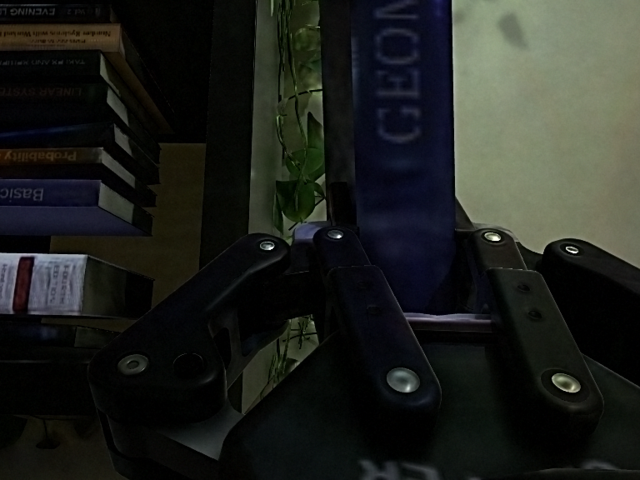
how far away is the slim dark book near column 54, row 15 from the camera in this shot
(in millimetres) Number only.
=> 440
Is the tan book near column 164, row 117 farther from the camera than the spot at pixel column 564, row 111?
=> no
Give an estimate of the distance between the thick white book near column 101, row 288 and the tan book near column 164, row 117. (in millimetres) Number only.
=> 245
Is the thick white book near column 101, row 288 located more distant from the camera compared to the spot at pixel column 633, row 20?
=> no
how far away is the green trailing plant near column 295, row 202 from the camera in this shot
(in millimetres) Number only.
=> 592
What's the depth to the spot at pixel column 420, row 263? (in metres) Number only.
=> 0.136
